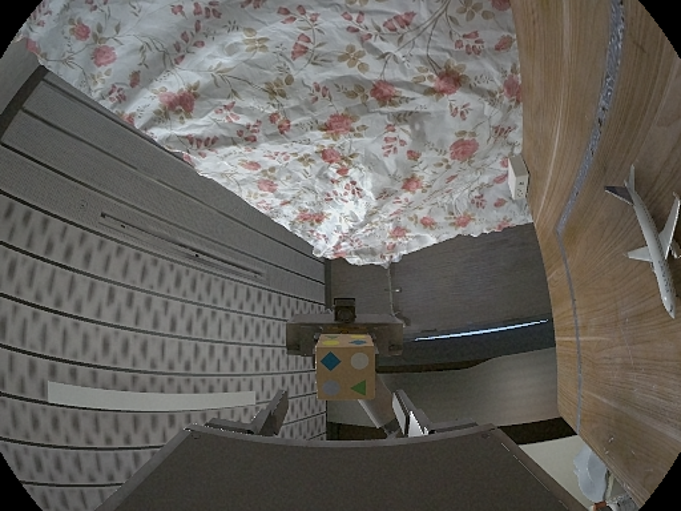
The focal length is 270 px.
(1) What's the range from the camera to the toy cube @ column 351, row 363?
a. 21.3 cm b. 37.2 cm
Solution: a.
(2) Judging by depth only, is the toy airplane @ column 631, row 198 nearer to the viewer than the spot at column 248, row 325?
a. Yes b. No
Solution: a.
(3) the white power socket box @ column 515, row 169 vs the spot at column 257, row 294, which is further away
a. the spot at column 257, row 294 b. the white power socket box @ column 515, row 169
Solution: a.
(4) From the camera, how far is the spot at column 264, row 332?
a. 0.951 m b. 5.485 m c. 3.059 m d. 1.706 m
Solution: d.
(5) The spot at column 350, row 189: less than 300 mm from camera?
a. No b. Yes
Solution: a.
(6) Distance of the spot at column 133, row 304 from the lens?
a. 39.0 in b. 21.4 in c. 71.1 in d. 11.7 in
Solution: a.
